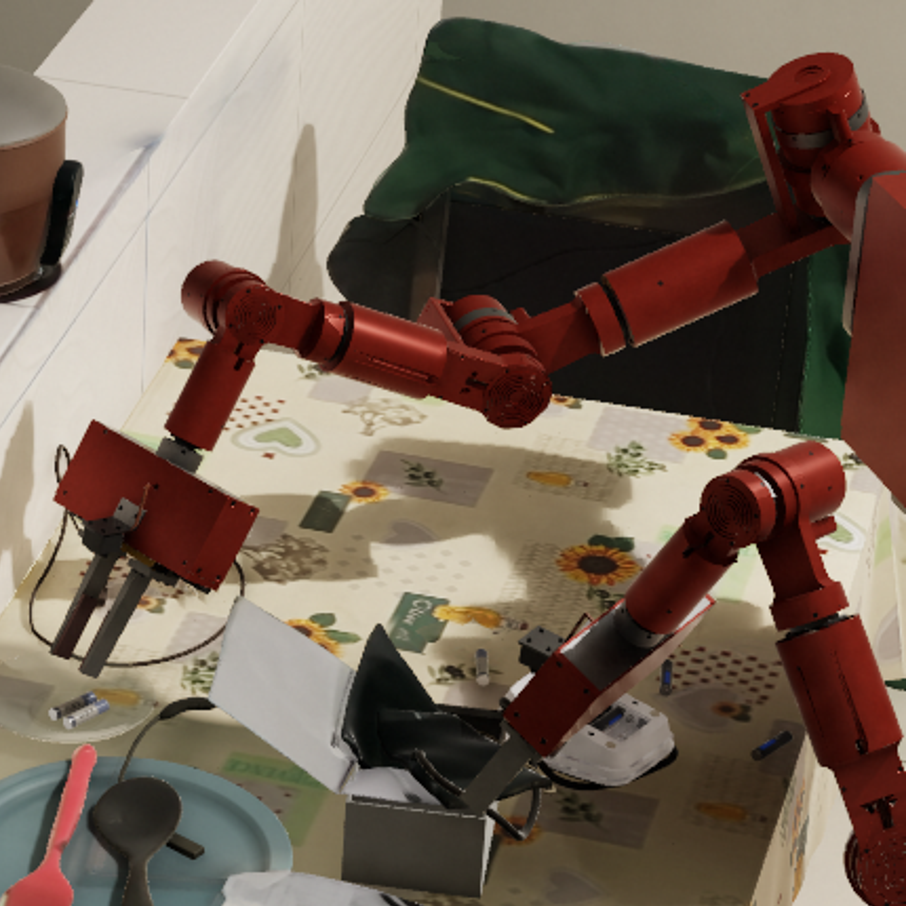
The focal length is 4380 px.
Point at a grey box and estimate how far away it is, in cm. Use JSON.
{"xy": [264, 660], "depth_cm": 335.2}
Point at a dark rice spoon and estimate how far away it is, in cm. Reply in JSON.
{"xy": [156, 816], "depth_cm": 337.2}
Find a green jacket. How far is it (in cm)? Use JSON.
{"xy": [525, 127], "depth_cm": 423.5}
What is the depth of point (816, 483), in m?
2.931
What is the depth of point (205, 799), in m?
3.408
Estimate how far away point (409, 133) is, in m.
4.283
